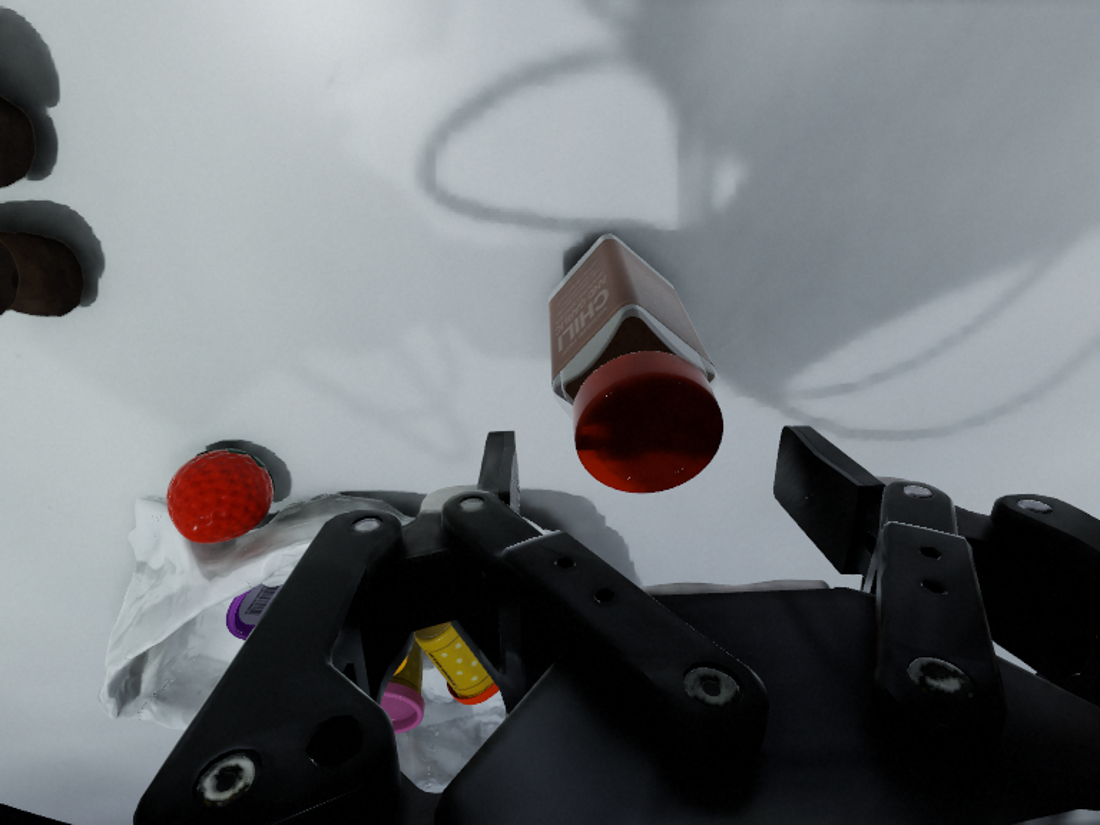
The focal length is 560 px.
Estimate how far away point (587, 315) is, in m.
0.197
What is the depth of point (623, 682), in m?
0.065
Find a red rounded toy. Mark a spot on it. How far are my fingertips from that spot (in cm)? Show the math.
Where the fingertips would meet: at (641, 448), depth ≈ 16.2 cm
Red rounded toy: at (224, 487), depth ≈ 27.2 cm
Ahead = object depth - fingertip depth = 27.2 - 16.2 = 11.0 cm
Right of the fingertips ≈ -18.3 cm
Down from the fingertips ≈ 2.6 cm
Distance = √(ahead² + right² + down²) = √(11.0² + (-18.3)² + 2.6²) = 21.5 cm
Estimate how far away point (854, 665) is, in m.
0.071
